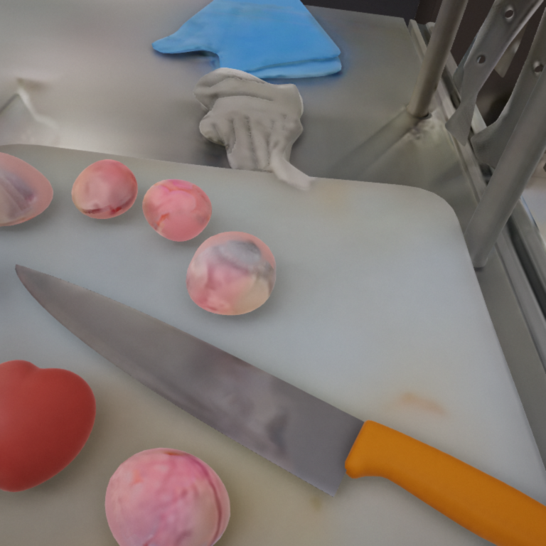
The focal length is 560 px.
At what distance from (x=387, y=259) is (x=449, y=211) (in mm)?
89

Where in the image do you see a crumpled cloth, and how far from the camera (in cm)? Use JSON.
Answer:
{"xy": [264, 129], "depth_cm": 52.9}

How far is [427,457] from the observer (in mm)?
283

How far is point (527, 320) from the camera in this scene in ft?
1.399

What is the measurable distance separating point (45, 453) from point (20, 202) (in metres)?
0.190

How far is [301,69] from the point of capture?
0.664m

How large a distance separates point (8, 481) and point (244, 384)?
0.125 m

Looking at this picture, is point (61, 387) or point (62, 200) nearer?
point (61, 387)

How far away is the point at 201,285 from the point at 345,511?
0.147 metres

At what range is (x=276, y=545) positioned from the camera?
0.264m

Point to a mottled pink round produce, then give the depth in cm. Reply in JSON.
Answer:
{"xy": [144, 490], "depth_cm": 23.1}

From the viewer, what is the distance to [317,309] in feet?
1.218

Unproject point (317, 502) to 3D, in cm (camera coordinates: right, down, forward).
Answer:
(2.2, 11.5, 28.1)

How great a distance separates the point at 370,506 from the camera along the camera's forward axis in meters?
0.283

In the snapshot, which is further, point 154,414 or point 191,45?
point 191,45

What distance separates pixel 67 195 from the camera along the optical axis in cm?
42.0

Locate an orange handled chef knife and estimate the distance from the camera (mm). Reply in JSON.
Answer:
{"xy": [314, 424], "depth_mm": 301}

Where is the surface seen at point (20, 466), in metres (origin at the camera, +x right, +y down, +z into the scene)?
(-0.108, 0.083, 0.239)

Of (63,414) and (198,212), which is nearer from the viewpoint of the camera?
(63,414)

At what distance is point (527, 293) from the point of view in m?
0.449
